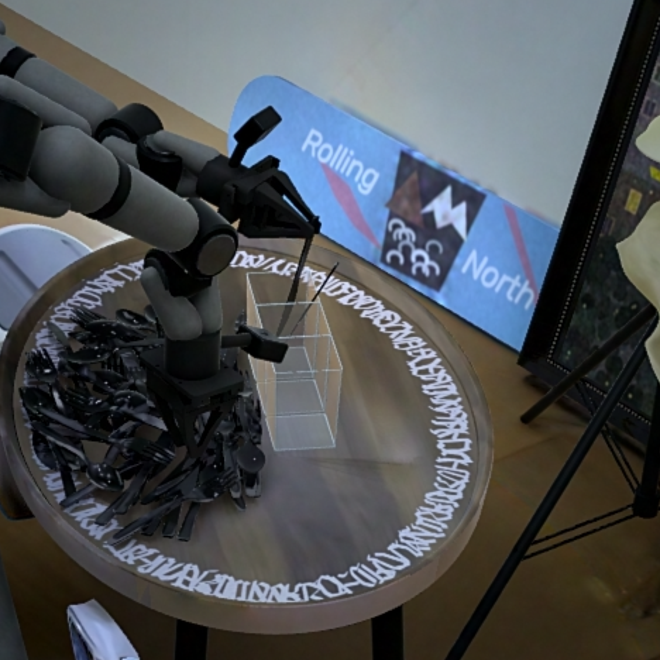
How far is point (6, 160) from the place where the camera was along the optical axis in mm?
2241

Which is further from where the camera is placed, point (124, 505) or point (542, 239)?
point (542, 239)

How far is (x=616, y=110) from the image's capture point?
3467mm

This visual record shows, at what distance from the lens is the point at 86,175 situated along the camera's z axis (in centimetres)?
228.4

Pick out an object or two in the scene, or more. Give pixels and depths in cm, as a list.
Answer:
- white package [96,635]: 251.4 cm
- black tripod stand [650,475]: 319.1 cm
- black fork [134,526]: 259.4 cm
- black spoon [251,460]: 269.3 cm

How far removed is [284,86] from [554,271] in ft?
2.302

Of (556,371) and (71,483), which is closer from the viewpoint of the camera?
(71,483)

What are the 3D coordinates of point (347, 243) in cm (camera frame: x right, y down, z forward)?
(2.8, -13.6, 395.6)

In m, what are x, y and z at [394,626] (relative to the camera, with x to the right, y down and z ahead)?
(0.070, 0.322, 2.735)

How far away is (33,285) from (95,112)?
0.343 metres

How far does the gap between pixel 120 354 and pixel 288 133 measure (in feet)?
4.162

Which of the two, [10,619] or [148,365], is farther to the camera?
[10,619]

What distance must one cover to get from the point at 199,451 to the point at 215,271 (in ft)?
0.718

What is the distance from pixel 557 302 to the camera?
3.564 m

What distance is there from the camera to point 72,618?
8.289 ft

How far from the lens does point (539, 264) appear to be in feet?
12.057

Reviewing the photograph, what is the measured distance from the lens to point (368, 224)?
392.1cm

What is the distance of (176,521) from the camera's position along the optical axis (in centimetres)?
262.1
